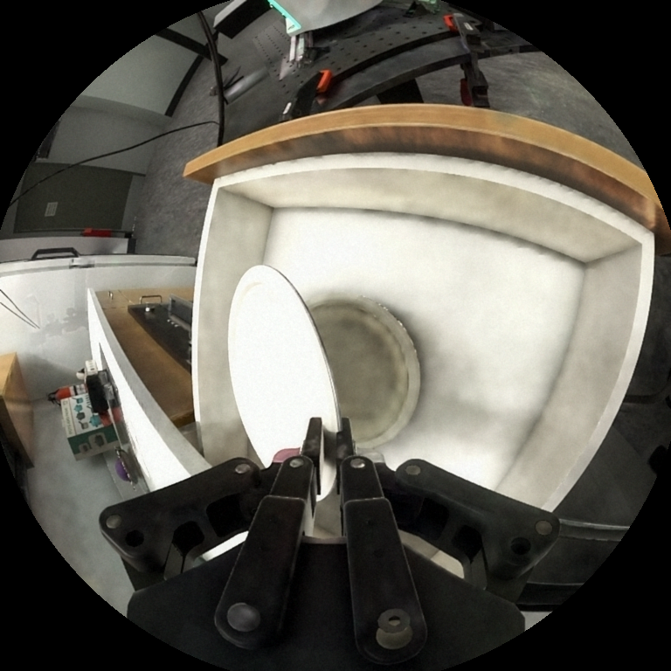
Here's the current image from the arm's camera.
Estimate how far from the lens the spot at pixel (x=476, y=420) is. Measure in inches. roughly 8.0 in
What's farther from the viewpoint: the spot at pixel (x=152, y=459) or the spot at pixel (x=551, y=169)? the spot at pixel (x=152, y=459)
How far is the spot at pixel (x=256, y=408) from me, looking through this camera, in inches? roughly 8.9 in
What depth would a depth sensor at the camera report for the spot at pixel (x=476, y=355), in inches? roughly 7.8 in
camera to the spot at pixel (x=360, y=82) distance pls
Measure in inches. roughly 6.9 in
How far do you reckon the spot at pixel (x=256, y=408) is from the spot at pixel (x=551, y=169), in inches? roughly 11.7 in
